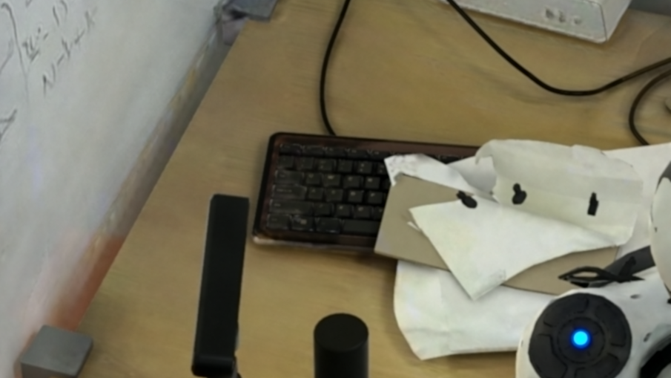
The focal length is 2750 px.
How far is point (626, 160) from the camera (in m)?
2.586
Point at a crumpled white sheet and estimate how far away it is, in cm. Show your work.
Pixel: (552, 203)
Endpoints: (422, 232), (617, 158)
Size in pixels = sqrt((617 - 422)**2 + (232 - 158)**2) = 209 px
Real size ~ 19.7 cm
Depth = focal length * real size / size in pixels = 2750 * 19.7 / 209 = 259.2 cm
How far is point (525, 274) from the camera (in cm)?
250.1
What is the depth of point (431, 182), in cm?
258.6
